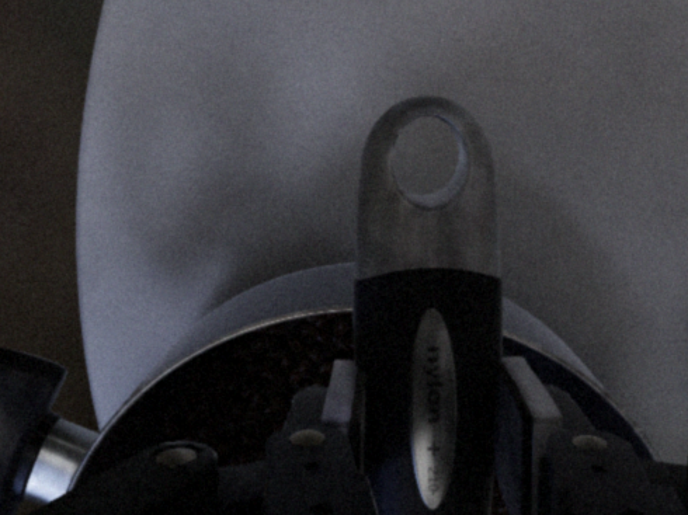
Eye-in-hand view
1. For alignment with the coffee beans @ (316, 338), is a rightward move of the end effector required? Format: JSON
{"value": false}
